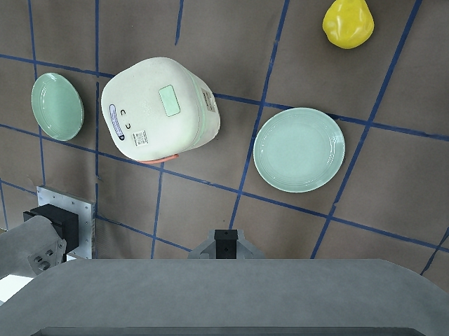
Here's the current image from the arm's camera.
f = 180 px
How big a vertical shift, in the end effector's frame, aims the gripper at the yellow fruit at [344, 29]? Roughly is fine. Answer: 28 cm up
Calculate the gripper-frame translation, excluding approach, that aligns the gripper with the white rice cooker. Roughly is fine. Answer: 10 cm left and 12 cm up
how far to the pale green plate at [308, 140] from the fingertips
Roughly is fine. Answer: 35 cm
